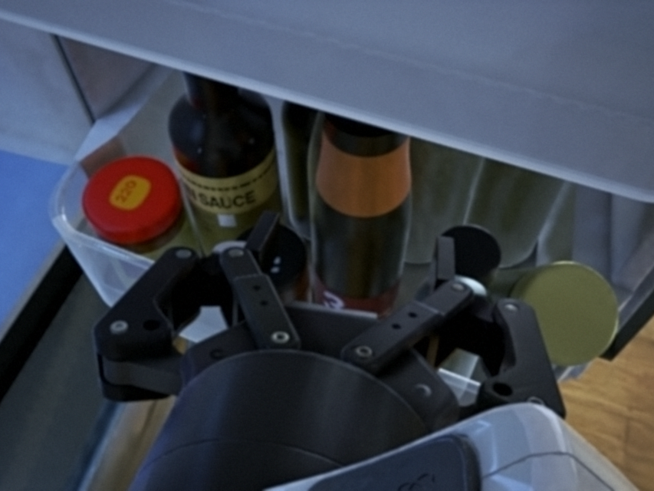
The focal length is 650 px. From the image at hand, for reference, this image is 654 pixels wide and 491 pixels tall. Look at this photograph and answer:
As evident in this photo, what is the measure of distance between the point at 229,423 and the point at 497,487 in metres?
0.074

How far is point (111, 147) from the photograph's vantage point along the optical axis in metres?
0.444

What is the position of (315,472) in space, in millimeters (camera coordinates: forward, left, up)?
(127, 2, -44)

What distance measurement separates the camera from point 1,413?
1.683 feet

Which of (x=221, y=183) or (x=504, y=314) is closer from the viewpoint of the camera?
(x=504, y=314)

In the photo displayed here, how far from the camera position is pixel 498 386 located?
19.1 centimetres

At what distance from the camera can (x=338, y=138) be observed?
273 mm

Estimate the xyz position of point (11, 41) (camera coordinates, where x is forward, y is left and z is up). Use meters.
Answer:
(0.505, 0.250, 0.162)

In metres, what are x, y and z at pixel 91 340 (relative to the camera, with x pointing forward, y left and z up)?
(0.548, 0.202, -0.081)

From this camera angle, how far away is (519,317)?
220mm

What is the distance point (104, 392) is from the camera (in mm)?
204

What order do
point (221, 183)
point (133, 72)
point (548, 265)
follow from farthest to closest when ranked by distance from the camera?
1. point (133, 72)
2. point (221, 183)
3. point (548, 265)

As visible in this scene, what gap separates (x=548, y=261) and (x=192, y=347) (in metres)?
0.321

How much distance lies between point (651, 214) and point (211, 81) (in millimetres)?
237

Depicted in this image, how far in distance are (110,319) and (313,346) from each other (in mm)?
64

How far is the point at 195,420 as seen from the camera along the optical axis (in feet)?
0.470

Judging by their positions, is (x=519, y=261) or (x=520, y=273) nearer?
(x=520, y=273)

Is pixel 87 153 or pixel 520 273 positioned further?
pixel 87 153

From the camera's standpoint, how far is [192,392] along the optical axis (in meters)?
0.157

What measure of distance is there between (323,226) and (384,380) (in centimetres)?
14.4

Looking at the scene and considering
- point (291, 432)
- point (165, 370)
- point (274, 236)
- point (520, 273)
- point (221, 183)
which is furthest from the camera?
point (221, 183)

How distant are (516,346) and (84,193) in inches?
12.25

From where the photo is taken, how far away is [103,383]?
0.202m
